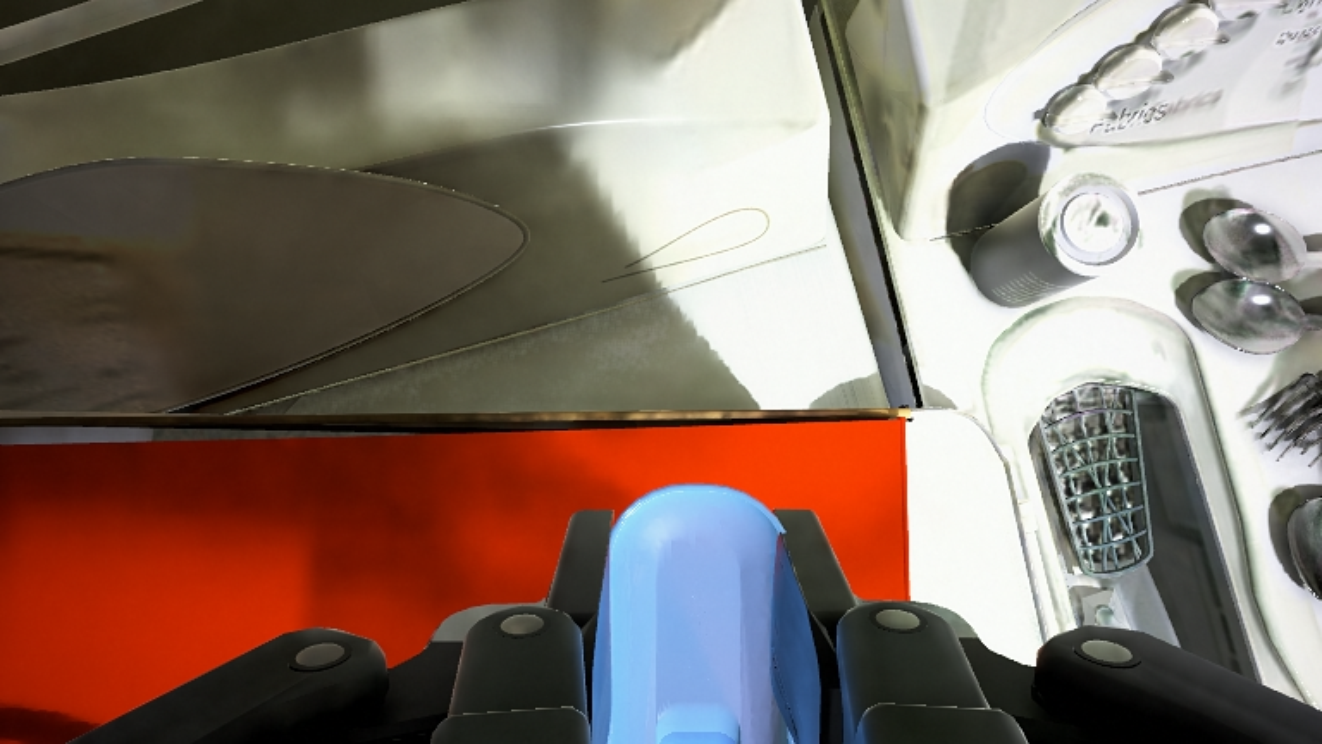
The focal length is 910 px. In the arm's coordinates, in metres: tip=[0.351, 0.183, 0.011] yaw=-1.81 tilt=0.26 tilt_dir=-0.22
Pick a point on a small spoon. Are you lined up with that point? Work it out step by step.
Small spoon: at (1240, 307)
Going straight down, the gripper lands at: (687, 542)
Offset right in the image ≈ 0.280 m
Offset up in the image ≈ 0.087 m
Image right, in the arm's axes = (cos(yaw), sin(yaw)) = (cos(-1.81), sin(-1.81)) = (-0.237, -0.972)
Image up, in the arm's axes = (-sin(yaw), cos(yaw)) = (0.972, -0.237)
Move = offset right · image right + offset up · image up = 0.280 · (-0.237, -0.972) + 0.087 · (0.972, -0.237) = (0.018, -0.293) m
Target = tip + move = (0.351, 0.183) + (0.018, -0.293) = (0.369, -0.110) m
Length of the move = √(0.018² + (-0.293)²) = 0.294 m
Lined up (within 0.02 m)? 0.294 ≥ 0.02, so no
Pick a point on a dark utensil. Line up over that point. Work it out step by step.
Dark utensil: at (1314, 383)
Going straight down, the gripper lands at: (687, 542)
Offset right in the image ≈ 0.316 m
Offset up in the image ≈ 0.049 m
Image right, in the arm's axes = (cos(yaw), sin(yaw)) = (cos(-1.81), sin(-1.81)) = (-0.237, -0.972)
Image up, in the arm's axes = (-sin(yaw), cos(yaw)) = (0.972, -0.237)
Move = offset right · image right + offset up · image up = 0.316 · (-0.237, -0.972) + 0.049 · (0.972, -0.237) = (-0.027, -0.319) m
Target = tip + move = (0.351, 0.183) + (-0.027, -0.319) = (0.324, -0.136) m
Length of the move = √((-0.027)² + (-0.319)²) = 0.320 m
Lined up to begin with (within 0.02 m)? 0.320 ≥ 0.02, so no
